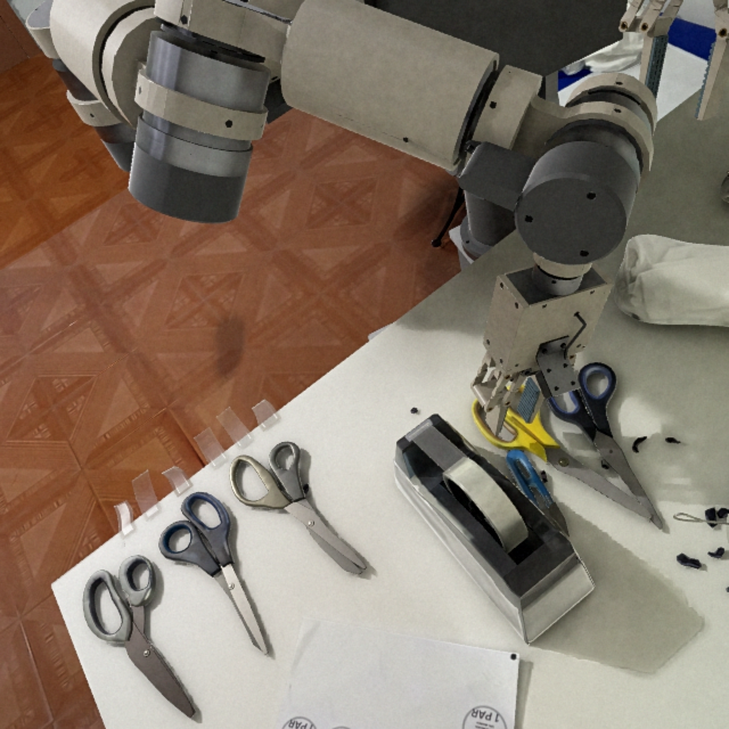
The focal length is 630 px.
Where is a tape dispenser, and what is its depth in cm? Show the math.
Location: (449, 502)
Edge pixels: (412, 429), (564, 612)
Apparent size = sqrt((564 - 412)**2 + (612 - 429)**2) = 238 px
Real size ~ 20.9 cm
Distance from the camera = focal length * real size / apparent size = 630 * 20.9 / 238 = 55.3 cm
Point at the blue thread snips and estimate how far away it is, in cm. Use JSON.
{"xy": [541, 488], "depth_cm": 62.9}
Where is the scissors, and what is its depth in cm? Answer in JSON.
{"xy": [227, 572], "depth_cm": 65.8}
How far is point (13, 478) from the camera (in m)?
1.944
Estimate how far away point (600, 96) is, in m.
0.359
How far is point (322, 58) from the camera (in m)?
0.358
